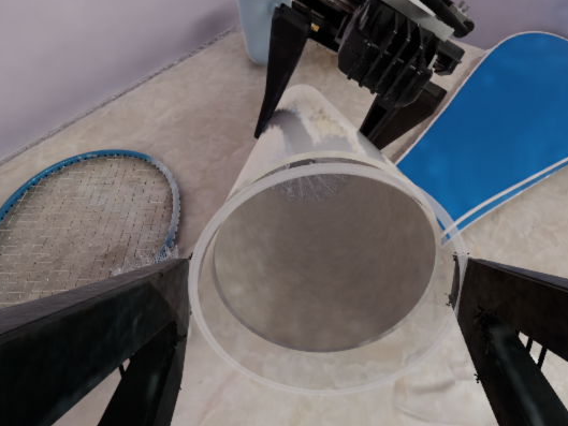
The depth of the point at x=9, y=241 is 0.38 m.
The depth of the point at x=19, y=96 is 0.47 m.
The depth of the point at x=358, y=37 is 0.12 m.
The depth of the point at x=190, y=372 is 0.30 m.
